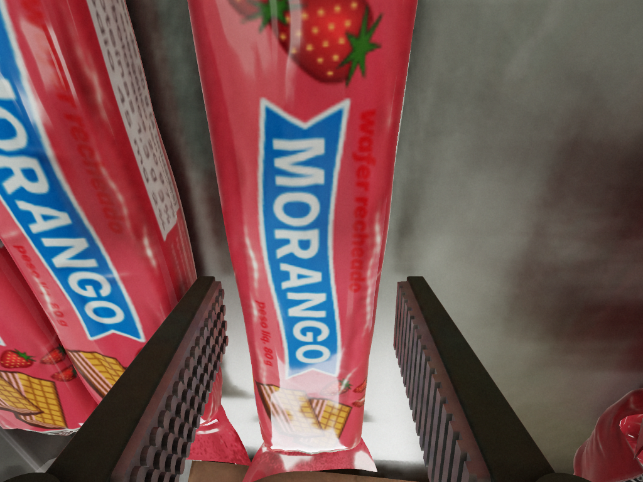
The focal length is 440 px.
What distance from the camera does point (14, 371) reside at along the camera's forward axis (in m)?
0.140

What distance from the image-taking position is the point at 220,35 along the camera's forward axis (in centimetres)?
7.7

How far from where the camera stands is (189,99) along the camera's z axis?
0.111 m

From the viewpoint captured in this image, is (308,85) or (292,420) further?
(292,420)

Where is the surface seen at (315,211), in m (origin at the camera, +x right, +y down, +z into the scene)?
(-0.001, -0.007, 0.100)

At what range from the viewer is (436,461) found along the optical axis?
8.3 centimetres

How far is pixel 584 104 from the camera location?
0.112 metres

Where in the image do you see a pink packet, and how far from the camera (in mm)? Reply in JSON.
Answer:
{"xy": [344, 71], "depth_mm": 80}

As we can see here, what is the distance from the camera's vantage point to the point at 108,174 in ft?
0.309

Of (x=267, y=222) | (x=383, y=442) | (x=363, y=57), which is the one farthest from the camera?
(x=383, y=442)

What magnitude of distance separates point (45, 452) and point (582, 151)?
25.5cm

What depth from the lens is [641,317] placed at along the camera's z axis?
0.166 meters

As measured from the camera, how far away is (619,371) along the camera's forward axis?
18.8 cm

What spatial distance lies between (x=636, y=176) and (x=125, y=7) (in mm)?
138

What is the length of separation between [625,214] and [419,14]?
0.090 metres

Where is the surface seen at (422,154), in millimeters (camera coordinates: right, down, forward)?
(28, -24, 121)

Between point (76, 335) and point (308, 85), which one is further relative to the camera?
point (76, 335)
